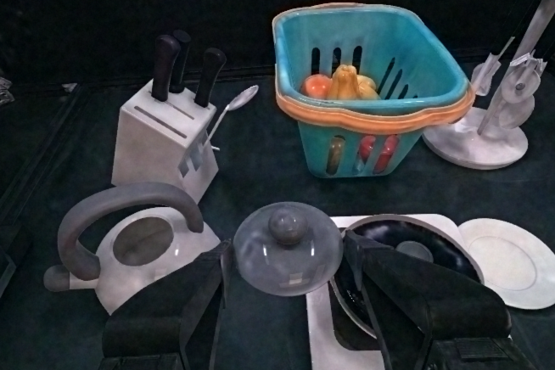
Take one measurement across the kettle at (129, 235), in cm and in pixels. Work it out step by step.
Real size ≈ 13.0 cm
Opposite edges: (48, 289), (190, 196)
Size in the image = √((190 - 48)² + (289 - 196)²) = 170 px
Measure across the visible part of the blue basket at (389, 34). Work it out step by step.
Real size ≈ 18.1 cm
Opposite edges: (275, 93), (470, 83)
Size in the image = √((470 - 275)² + (93 - 83)²) = 195 px
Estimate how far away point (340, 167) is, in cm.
34.1
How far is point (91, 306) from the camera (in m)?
0.28
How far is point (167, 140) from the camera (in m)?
0.26
